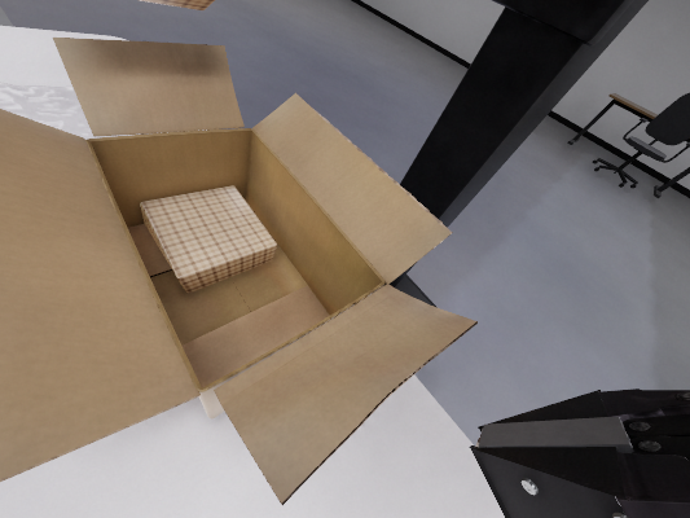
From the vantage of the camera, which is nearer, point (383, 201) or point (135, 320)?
point (135, 320)

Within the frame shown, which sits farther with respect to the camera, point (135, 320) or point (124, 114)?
point (124, 114)

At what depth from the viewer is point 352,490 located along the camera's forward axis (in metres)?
0.208

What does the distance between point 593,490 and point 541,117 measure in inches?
29.69

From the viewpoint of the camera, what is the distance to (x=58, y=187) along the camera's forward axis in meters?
0.148

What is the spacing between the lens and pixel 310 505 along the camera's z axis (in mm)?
194

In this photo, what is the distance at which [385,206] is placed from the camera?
0.228 m

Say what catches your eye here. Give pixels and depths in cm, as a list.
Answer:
- brown cardboard box (44, 262): 11.4 cm

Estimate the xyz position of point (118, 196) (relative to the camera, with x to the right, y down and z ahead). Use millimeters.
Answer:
(-214, -59, 241)

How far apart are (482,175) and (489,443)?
2.287ft

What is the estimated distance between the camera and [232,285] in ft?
0.892

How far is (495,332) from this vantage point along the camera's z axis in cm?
151.7

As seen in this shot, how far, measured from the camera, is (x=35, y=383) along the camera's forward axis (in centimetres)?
8.6

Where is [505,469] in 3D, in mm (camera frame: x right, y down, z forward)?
(46, 61, 82)

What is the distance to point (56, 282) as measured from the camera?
0.112 m

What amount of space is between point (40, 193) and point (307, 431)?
0.607 feet

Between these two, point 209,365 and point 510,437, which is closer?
point 510,437

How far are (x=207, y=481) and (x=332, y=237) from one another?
0.200 meters
